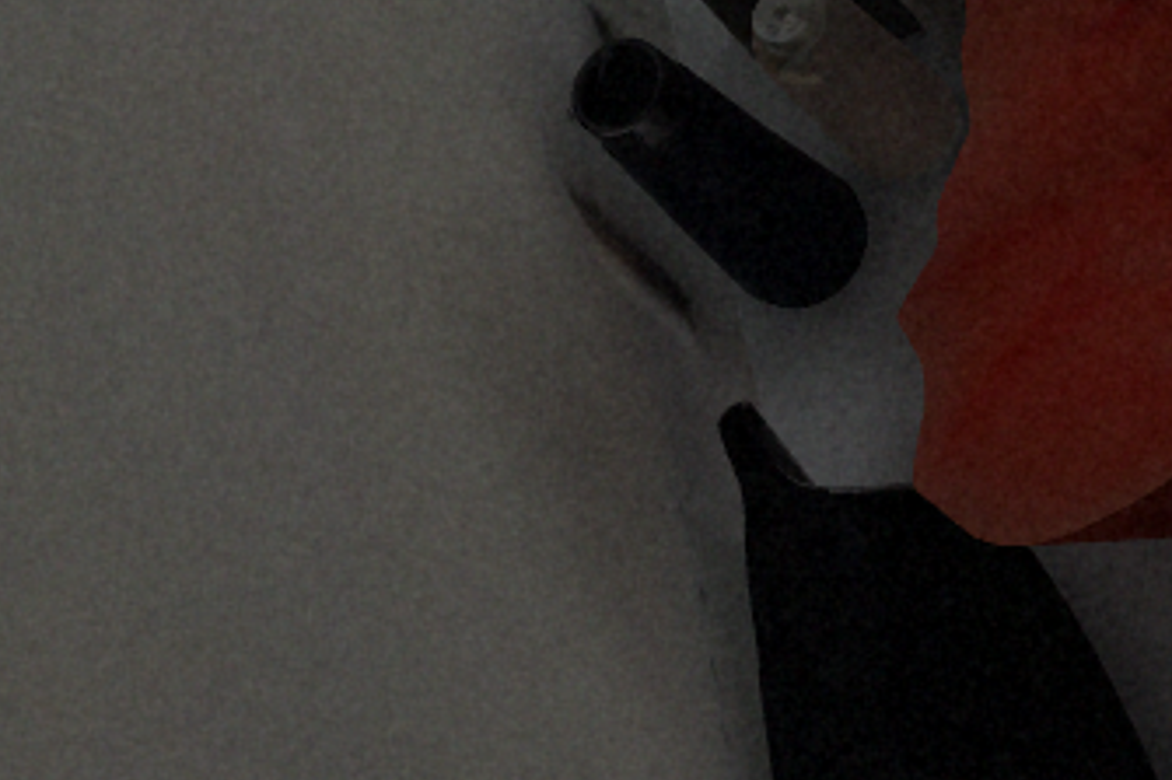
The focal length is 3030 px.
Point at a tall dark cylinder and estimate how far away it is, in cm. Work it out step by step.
Pixel: (662, 110)
Endpoints: (671, 216), (762, 125)
Span in pixels = sqrt((762 - 671)**2 + (216 - 125)**2) = 129 px
Real span ~ 5.4 cm
Distance = focal length * real span / span in pixels = 3030 * 5.4 / 129 = 126.8 cm
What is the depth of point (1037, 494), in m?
1.067
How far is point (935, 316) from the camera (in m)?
1.124
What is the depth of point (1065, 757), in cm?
112.5
